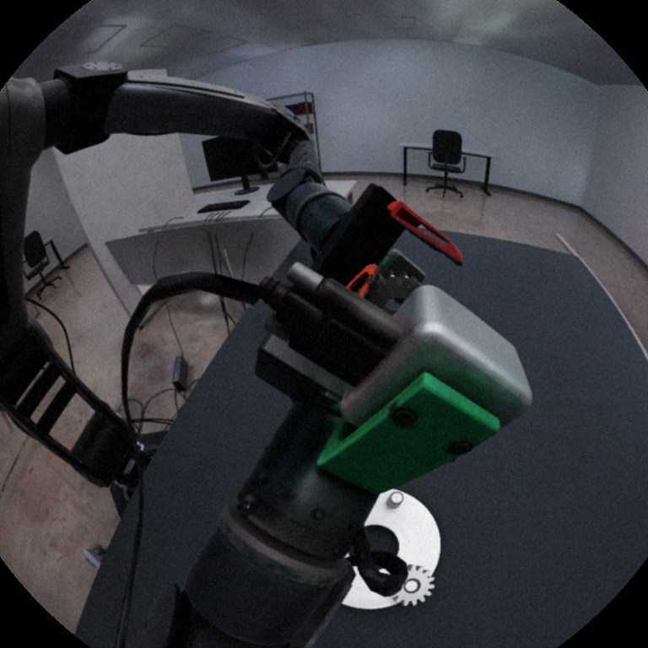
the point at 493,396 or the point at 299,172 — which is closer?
the point at 493,396

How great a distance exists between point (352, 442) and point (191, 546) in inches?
11.90

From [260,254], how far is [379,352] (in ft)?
4.240

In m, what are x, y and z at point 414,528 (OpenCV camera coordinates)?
(0.092, 0.207, 0.214)

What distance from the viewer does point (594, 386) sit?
291 millimetres

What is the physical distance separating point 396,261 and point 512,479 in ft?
0.945

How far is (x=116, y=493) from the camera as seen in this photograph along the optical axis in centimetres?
70.7

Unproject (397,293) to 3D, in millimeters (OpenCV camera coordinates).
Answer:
(44, -18, 158)

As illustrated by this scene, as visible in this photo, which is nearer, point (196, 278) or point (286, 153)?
point (196, 278)

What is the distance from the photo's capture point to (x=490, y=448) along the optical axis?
0.890 ft

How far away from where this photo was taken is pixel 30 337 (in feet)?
0.971

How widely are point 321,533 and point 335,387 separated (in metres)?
0.059

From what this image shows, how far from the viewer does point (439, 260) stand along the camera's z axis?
600 mm

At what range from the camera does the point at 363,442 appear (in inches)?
2.73

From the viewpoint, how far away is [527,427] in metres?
0.279

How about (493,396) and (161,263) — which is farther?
(161,263)

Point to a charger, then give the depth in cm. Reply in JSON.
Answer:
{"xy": [181, 385], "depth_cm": 144.9}

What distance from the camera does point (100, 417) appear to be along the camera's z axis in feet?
1.527
